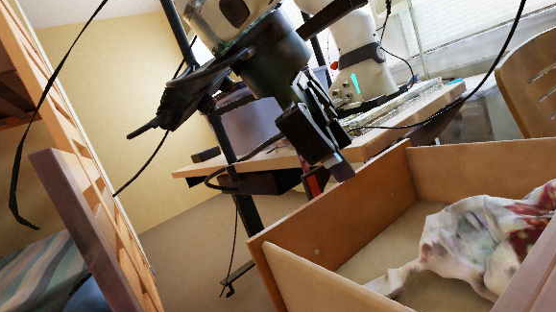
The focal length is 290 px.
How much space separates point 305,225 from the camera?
41.1 cm

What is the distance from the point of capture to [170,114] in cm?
24.9

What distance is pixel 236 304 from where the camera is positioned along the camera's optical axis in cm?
148.4

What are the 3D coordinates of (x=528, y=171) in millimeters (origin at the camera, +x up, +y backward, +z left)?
(-21, -382, -336)

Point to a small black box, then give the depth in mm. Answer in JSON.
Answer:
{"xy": [201, 157], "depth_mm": 1430}

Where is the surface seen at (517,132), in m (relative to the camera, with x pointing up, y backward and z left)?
(0.085, -1.045, -0.876)

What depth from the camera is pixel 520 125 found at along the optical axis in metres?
0.47

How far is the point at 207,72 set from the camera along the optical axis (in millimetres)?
214

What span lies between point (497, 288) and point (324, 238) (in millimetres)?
213

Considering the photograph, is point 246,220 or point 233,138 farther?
point 246,220

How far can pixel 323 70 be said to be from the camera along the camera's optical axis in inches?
45.41

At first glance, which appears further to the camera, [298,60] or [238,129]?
[238,129]

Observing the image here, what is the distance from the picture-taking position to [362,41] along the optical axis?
741mm

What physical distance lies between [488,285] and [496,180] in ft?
0.69

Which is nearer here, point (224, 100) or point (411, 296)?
point (411, 296)

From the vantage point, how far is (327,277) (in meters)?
0.26

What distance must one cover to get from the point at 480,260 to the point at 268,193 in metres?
0.81

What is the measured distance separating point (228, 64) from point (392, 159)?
0.39m
